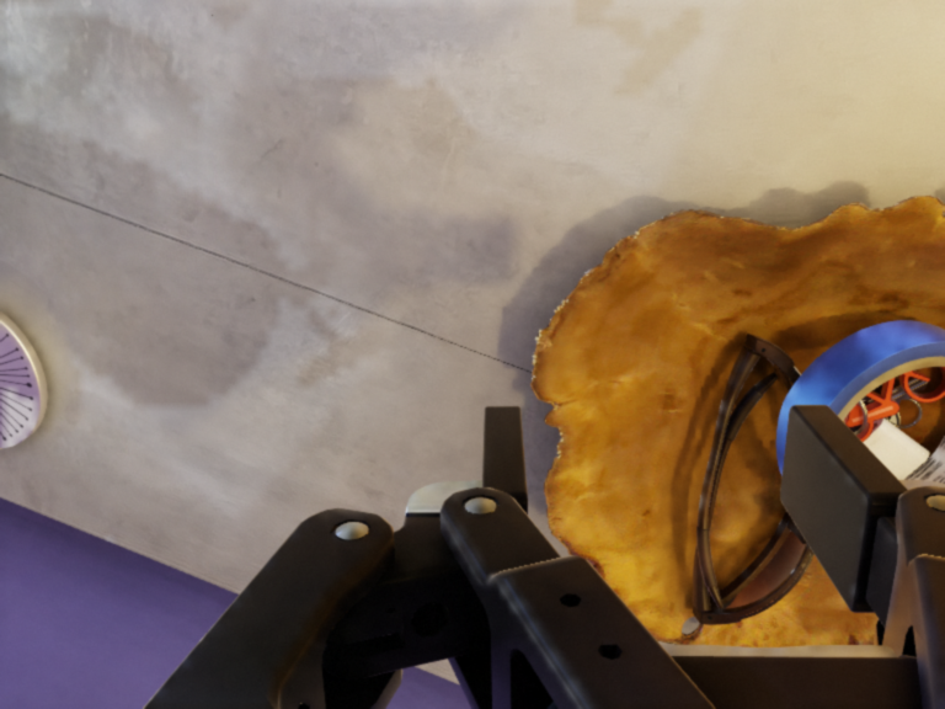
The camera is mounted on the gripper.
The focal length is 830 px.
Distance of the point at (498,213) from the gripper fingertips?
=> 244 mm.
In the end effector frame, what up/down move lines me up with the black sunglasses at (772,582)?
=> Down: 156 mm.
Is the point at (404,405) less than 220 mm from the gripper's fingertips?
=> Nope.
I need the approach-axis distance from the fingertips to the point at (666,401).
=> 211 mm.
In image terms, is the black sunglasses left of the end effector?
=> Nope.
Before grasping the point at (666,401), does the gripper need to go left?
=> Nope.
